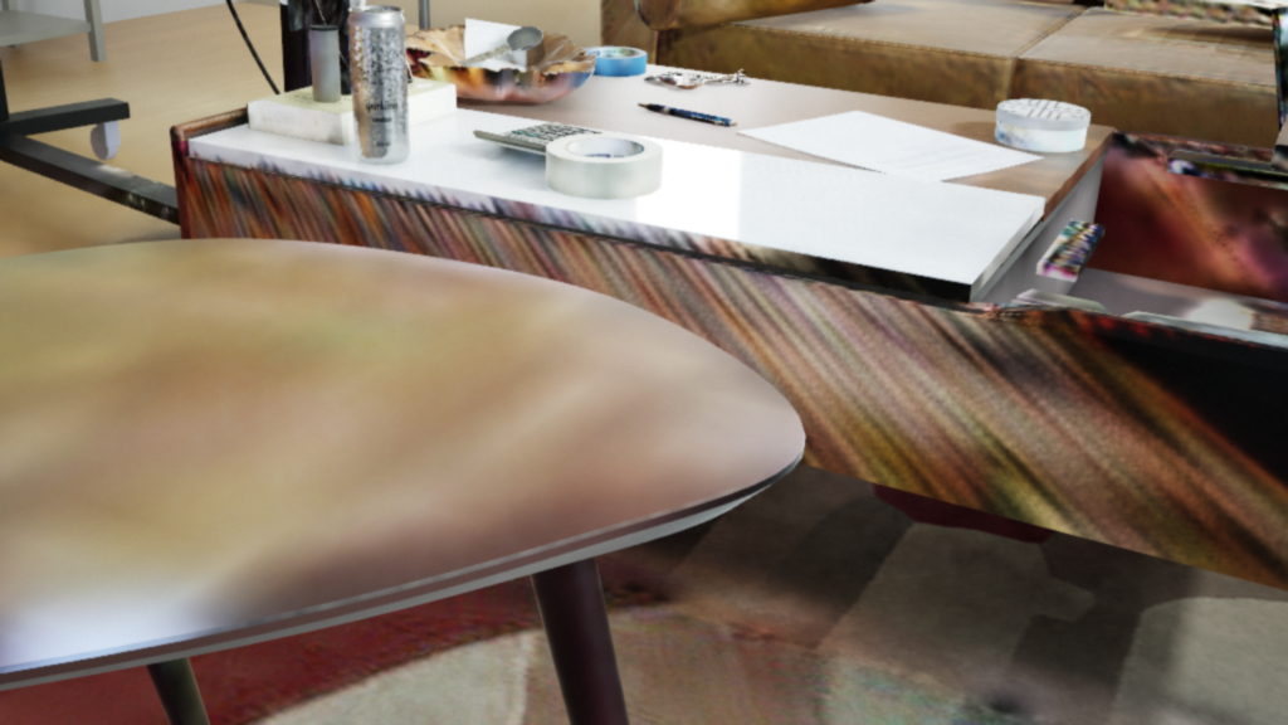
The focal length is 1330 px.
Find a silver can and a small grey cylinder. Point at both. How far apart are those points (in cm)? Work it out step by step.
Silver can: at (371, 77), depth ≈ 133.9 cm
Small grey cylinder: at (326, 40), depth ≈ 145.8 cm
Gap across the image ≈ 9.9 cm
Depth gap = 145.8 - 133.9 = 11.9 cm
Straight-line distance = sqrt(gap across the image^2 + depth gap^2) = sqrt(9.9^2 + 11.9^2) = 15.5 cm
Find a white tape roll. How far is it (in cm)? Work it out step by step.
Position in the image: (591, 159)
Edges: (545, 166), (662, 166)
Size in the image = 662 - 545 = 117 px
Actual size ≈ 11.5 cm
Distance from the camera = focal length * actual size / size in the image = 1330 * 11.5 / 117 = 130.7 cm
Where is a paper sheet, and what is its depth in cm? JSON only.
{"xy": [889, 147], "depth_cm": 152.5}
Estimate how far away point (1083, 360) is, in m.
1.064
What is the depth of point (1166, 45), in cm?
223.8
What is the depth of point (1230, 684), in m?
1.285
